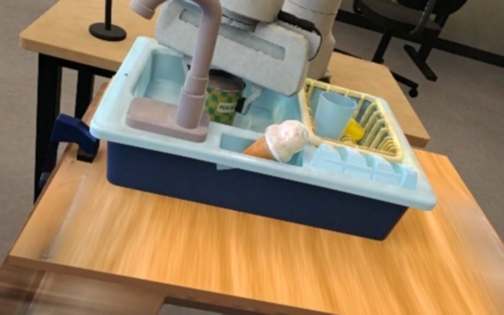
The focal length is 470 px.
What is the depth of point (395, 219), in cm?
56.2
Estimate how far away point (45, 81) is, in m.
0.92
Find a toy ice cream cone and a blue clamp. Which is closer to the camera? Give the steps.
Toy ice cream cone: at (283, 134), depth ≈ 50.4 cm
Blue clamp: at (87, 154), depth ≈ 55.6 cm
Depths: 50.4 < 55.6
Closer to the camera: toy ice cream cone
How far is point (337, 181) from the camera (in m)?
0.52
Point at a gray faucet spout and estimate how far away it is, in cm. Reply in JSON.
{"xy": [206, 54], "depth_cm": 45.6}
